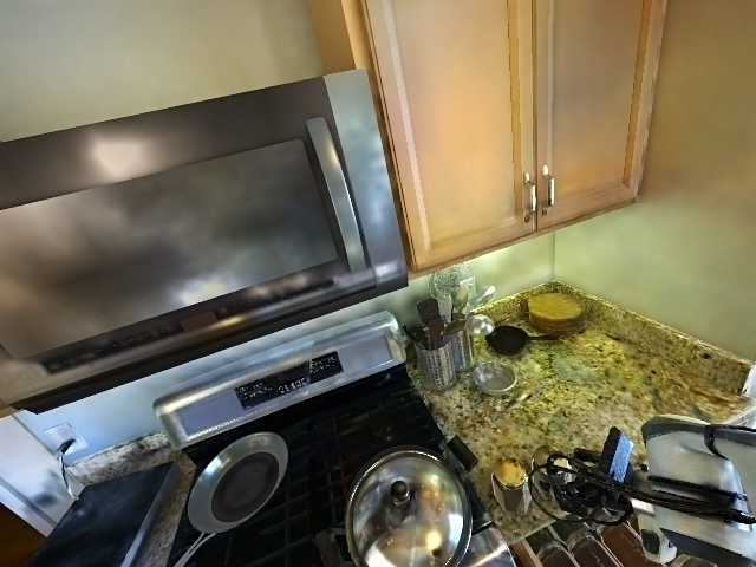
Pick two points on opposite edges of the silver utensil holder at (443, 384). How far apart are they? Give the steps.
Actual size: about 11.5 cm
Edge pixels: (418, 362), (452, 357)
Size in the image = sqrt((452 - 418)^2 + (362 - 357)^2) = 34 px
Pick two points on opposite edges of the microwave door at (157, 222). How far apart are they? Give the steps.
Actual size: about 39.3 cm
Edge pixels: (130, 116), (191, 350)
Size in the image = sqrt((191 - 130)^2 + (350 - 116)^2) = 242 px
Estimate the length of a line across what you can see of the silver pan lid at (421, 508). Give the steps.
Actual size: about 26.7 cm
Edge pixels: (347, 508), (471, 508)
Size in the image = 471 - 347 = 124 px
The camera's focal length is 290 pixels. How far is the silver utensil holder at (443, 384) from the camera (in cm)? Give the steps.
Depth = focal length * actual size / size in the image = 290 * 11.5 / 34 = 98.1 cm
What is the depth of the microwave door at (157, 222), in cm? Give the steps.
Depth = focal length * actual size / size in the image = 290 * 39.3 / 242 = 47.1 cm
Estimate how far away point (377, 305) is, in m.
1.099
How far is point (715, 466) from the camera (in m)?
0.404
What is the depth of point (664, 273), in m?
0.868
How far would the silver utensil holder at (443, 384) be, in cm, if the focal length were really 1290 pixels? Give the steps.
Depth = focal length * actual size / size in the image = 1290 * 11.5 / 34 = 436.3 cm
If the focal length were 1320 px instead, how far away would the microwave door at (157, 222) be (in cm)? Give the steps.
Depth = focal length * actual size / size in the image = 1320 * 39.3 / 242 = 214.4 cm
